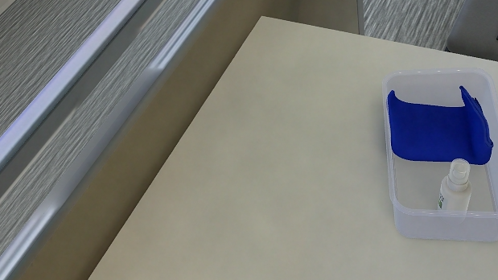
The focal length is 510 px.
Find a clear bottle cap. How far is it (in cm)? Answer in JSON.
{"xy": [461, 171], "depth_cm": 61.6}
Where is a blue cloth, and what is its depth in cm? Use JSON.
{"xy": [421, 121], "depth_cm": 78.4}
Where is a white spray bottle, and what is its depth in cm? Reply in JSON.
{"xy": [448, 191], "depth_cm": 65.2}
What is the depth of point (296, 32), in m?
1.027
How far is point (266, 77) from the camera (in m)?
0.968
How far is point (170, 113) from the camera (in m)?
0.892
